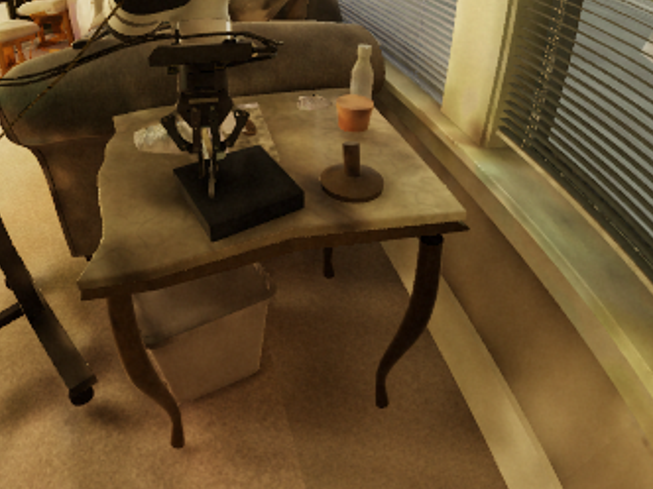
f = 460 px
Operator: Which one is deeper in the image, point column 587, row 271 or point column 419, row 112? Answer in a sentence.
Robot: My answer is point column 419, row 112.
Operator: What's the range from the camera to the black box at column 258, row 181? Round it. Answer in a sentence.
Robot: The black box at column 258, row 181 sits about 65 centimeters away.
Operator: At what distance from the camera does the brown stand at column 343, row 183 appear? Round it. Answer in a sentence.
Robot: It's 68 centimeters away.
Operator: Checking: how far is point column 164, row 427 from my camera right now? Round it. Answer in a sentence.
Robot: I'd say 97 centimeters.
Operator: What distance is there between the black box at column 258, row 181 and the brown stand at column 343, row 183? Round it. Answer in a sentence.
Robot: I get 13 centimeters.
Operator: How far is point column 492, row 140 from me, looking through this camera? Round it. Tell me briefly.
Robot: About 87 centimeters from the camera.
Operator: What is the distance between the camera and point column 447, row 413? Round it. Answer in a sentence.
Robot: The camera is 106 centimeters from point column 447, row 413.
